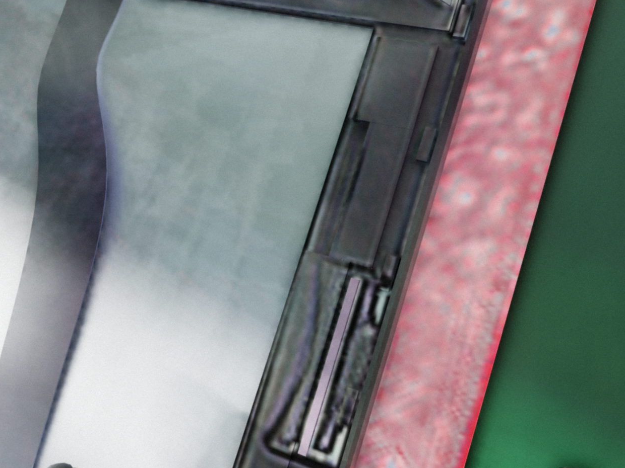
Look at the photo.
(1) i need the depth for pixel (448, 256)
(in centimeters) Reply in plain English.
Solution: Measured from the camera, pixel (448, 256) is 11.9 centimeters away.
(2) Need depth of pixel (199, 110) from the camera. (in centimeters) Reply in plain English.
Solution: Looking through the camera, pixel (199, 110) is about 13.7 centimeters away.
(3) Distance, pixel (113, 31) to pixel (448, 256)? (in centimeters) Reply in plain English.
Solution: Pixel (113, 31) and pixel (448, 256) are 8.6 centimeters apart.
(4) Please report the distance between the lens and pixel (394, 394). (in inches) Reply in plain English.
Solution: Pixel (394, 394) has a depth from the camera of 4.6 inches.
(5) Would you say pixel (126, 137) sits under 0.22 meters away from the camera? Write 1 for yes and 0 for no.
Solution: 1
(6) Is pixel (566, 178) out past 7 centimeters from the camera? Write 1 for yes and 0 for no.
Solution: 1
